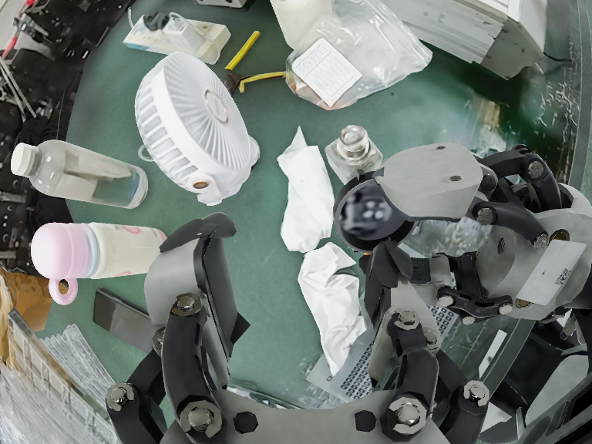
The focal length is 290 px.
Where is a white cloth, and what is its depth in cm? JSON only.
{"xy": [335, 288], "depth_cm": 34.7}
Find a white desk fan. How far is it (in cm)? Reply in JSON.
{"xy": [176, 89], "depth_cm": 20.6}
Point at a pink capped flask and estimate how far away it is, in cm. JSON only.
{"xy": [125, 259], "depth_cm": 31.1}
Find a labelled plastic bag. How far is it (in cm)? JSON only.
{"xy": [334, 48], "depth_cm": 32.6}
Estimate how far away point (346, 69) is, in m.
0.330
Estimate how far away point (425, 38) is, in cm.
32.5
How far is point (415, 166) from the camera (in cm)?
12.1
